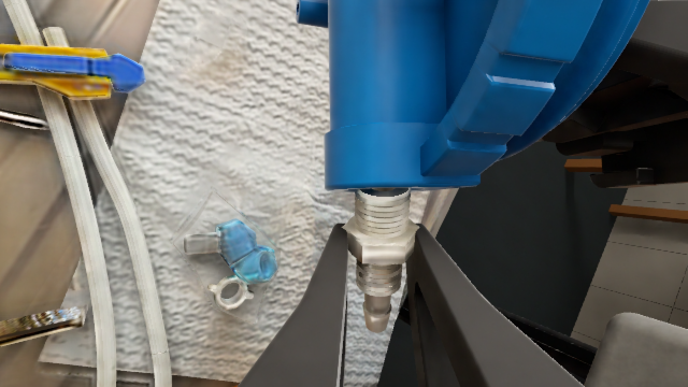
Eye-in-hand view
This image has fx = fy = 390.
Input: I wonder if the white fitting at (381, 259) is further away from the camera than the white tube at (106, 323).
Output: no
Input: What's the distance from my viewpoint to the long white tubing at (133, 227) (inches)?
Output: The camera is 8.1 in from the long white tubing at (133, 227).
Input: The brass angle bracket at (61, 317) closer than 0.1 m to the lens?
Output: no
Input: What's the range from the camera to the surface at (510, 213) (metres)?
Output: About 1.677 m.
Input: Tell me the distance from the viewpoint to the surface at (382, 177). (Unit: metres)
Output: 0.078 m, roughly.
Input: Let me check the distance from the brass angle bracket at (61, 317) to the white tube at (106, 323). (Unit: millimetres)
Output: Roughly 20 mm.
